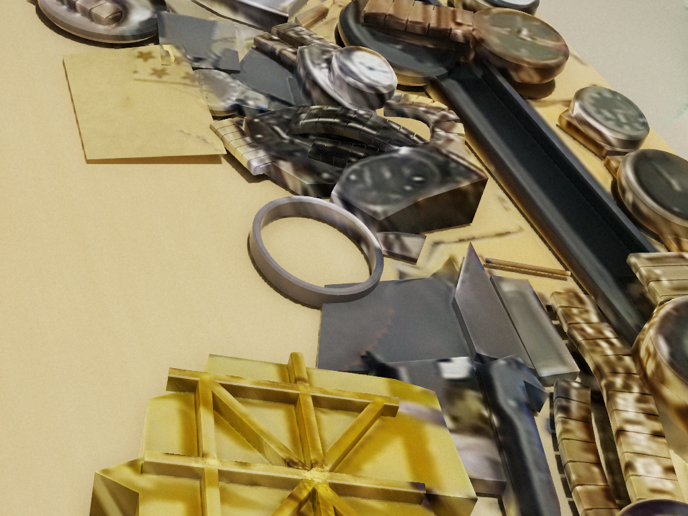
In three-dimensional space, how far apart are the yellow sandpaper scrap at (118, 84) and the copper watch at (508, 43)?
12.2 cm
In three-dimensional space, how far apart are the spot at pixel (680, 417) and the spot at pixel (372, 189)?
9.1 cm
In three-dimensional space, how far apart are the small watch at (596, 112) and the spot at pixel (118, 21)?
14.2 cm
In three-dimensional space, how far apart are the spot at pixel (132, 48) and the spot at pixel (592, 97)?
13.7 cm
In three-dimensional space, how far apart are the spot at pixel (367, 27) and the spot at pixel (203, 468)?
20.2 cm
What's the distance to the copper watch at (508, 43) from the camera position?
35.6 cm
